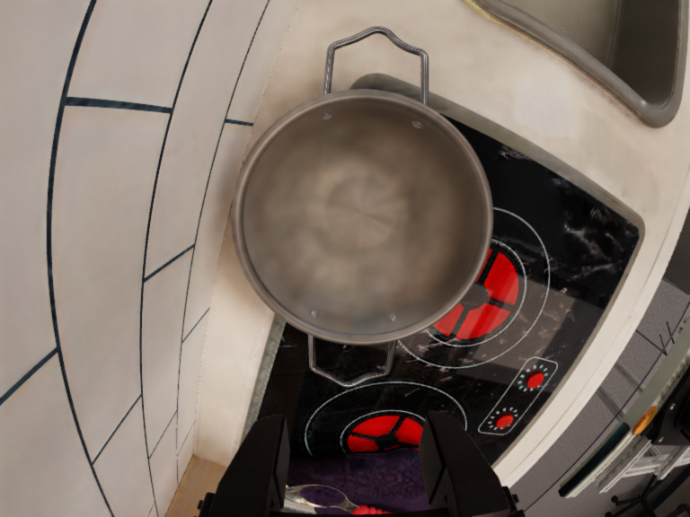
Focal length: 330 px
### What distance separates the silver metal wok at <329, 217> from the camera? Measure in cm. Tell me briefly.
Maybe 14.7 cm.

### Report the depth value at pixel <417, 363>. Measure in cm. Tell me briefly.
Roughly 17.3 cm from the viewpoint.

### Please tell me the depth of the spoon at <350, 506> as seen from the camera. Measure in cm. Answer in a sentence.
It's roughly 18.6 cm from the lens.

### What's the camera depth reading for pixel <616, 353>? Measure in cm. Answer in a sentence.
It's about 17.7 cm away.

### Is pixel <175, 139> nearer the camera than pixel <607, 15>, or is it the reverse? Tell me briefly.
Should be pixel <175, 139>.

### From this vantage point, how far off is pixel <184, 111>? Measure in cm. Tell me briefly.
Maybe 7.6 cm.

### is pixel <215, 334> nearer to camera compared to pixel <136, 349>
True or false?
False

